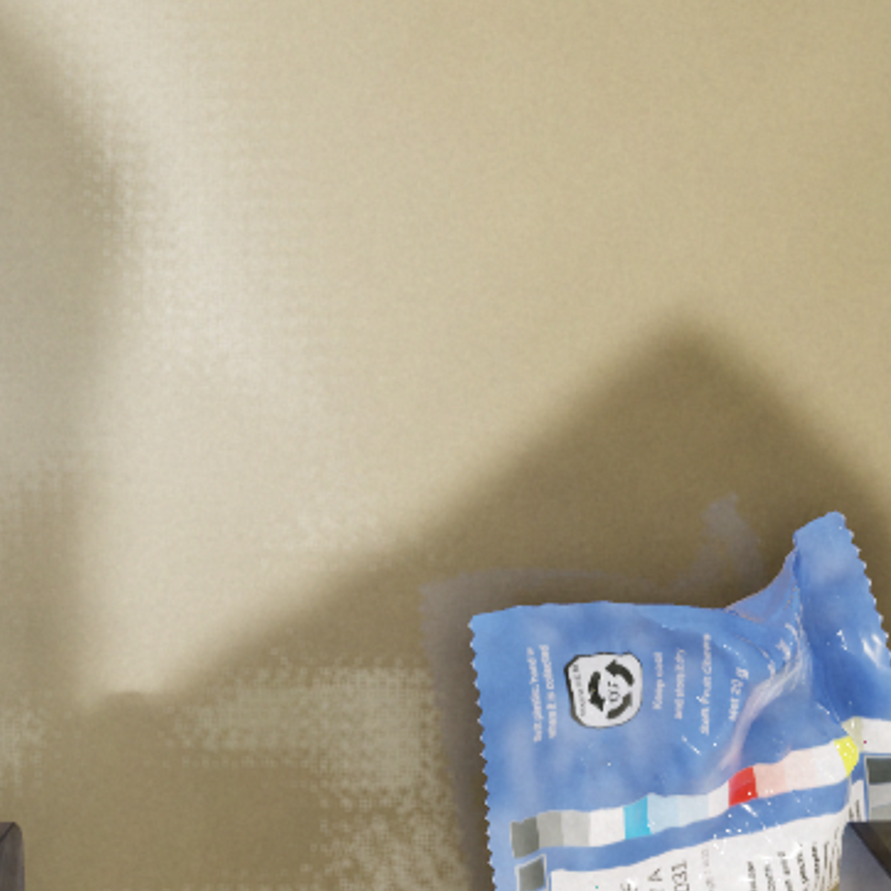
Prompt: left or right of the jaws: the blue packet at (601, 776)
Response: right

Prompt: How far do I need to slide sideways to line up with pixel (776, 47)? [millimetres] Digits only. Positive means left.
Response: -59

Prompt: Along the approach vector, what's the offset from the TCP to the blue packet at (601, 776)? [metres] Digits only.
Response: 0.058

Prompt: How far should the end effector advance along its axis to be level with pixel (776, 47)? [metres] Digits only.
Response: 0.090

